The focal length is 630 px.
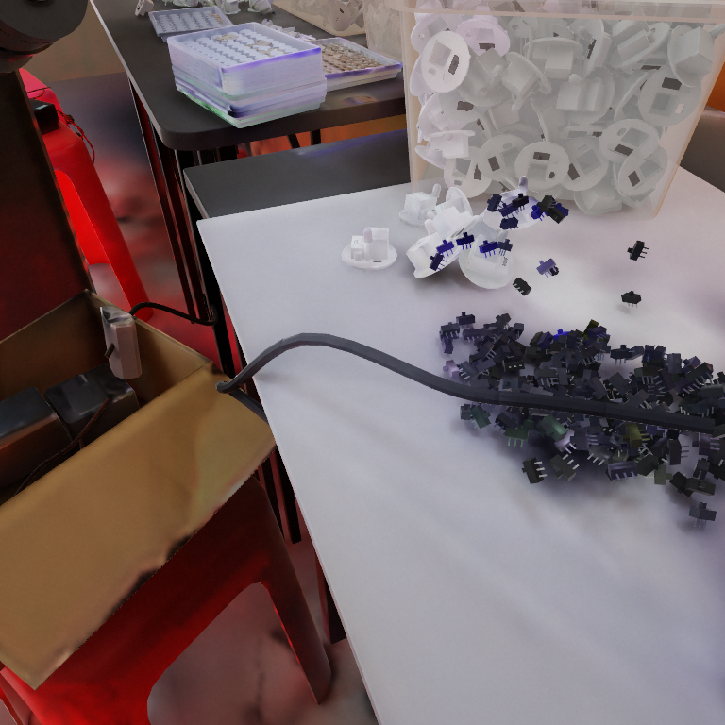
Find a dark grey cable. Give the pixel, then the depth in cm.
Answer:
(509, 398), 22.5 cm

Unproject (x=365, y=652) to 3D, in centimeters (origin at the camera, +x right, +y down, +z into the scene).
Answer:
(0.1, 9.1, 20.0)

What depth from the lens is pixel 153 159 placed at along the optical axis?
129.2 cm

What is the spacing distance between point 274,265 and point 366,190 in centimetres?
12.5

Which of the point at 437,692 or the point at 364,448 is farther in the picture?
the point at 364,448

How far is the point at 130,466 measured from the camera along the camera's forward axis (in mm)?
493

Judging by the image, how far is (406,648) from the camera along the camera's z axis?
0.200 m

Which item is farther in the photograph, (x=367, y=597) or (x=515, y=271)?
(x=515, y=271)

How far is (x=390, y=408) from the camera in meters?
0.283

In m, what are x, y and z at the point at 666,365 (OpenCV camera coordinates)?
(0.141, 0.002, 0.292)

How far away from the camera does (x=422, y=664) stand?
197 mm

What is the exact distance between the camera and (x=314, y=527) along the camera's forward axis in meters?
0.236

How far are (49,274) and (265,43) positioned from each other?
475mm

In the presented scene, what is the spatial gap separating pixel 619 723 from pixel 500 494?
0.278ft

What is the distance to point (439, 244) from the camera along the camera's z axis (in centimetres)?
35.4

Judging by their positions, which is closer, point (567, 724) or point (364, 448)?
point (567, 724)

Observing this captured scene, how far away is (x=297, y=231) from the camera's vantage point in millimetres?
407

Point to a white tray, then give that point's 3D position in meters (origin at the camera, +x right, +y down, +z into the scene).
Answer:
[212,56], at (-0.134, -0.275, 0.568)
